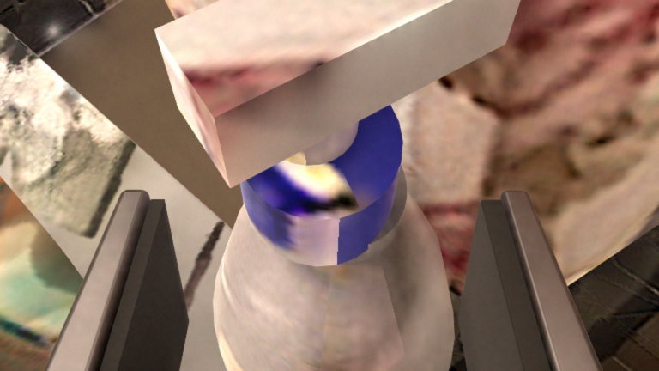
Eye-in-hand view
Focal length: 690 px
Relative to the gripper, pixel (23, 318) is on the left.
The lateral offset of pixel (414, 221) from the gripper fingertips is 18 millimeters to the right.
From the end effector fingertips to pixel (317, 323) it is 35 millimeters.
